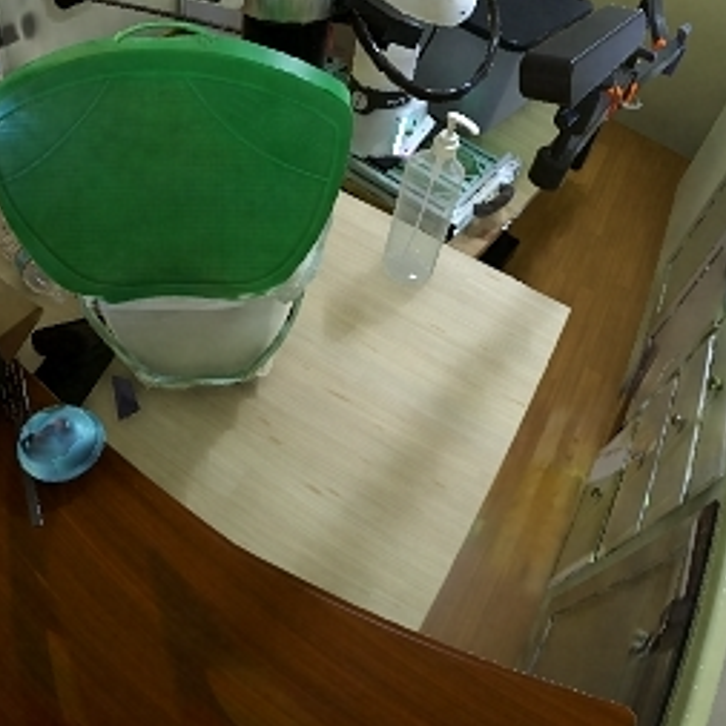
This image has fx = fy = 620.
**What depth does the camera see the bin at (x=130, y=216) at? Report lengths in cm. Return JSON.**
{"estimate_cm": 43.0}

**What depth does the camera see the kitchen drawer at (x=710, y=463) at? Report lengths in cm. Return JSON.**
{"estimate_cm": 91.2}

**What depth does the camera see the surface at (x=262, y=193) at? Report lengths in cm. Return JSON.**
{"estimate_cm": 43.5}

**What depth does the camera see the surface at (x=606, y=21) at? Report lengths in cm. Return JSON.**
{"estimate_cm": 35.4}

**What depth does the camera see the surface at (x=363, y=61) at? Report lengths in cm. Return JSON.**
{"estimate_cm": 95.8}

